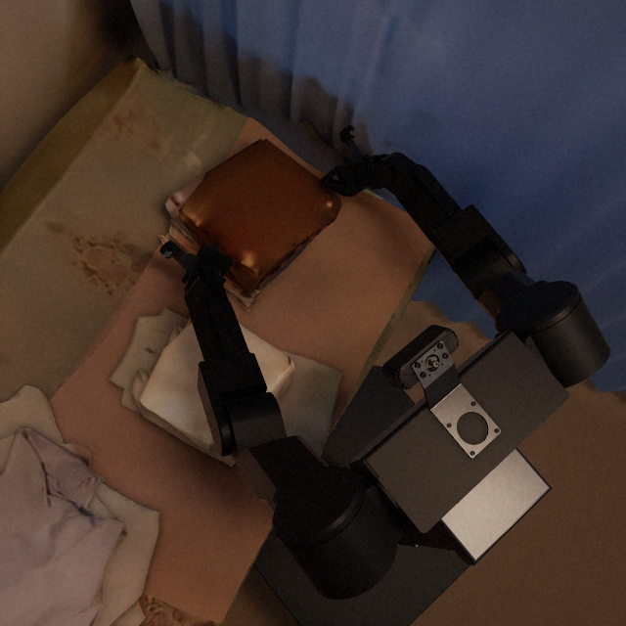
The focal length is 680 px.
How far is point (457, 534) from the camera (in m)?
0.907
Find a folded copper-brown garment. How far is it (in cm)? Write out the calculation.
Position in the image: (256, 224)
Edges: (217, 245), (304, 167)
Apparent size = sqrt((304 - 217)^2 + (245 - 167)^2) = 117 px
Actual size ≈ 27.6 cm
Distance from the camera = focal length * actual size / apparent size = 680 * 27.6 / 117 = 160.4 cm
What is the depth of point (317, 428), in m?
1.492
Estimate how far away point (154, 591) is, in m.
1.372
